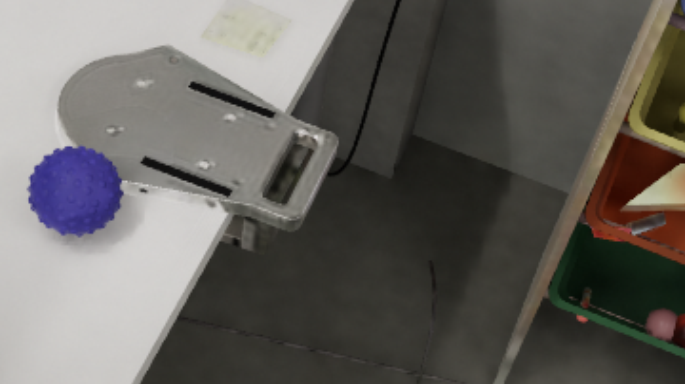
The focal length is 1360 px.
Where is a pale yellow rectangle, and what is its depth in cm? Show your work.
Position in the image: (227, 25)
Edge pixels: (216, 15), (275, 41)
Size in pixels = sqrt((275 - 216)**2 + (41 - 15)**2) = 64 px
True size ~ 7.3 cm
Depth = focal length * true size / size in pixels = 1360 * 7.3 / 64 = 155.1 cm
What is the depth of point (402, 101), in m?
2.201
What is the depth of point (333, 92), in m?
2.238
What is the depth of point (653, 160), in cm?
196.4
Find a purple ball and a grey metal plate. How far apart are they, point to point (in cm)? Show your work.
Purple ball: pixel (77, 175), depth ~ 124.9 cm
Grey metal plate: pixel (160, 94), depth ~ 140.3 cm
Difference in the image plane ~ 9.6 cm
Depth difference = 140.3 - 124.9 = 15.4 cm
Distance = sqrt(difference in the image plane**2 + depth difference**2) = sqrt(9.6**2 + 15.4**2) = 18.1 cm
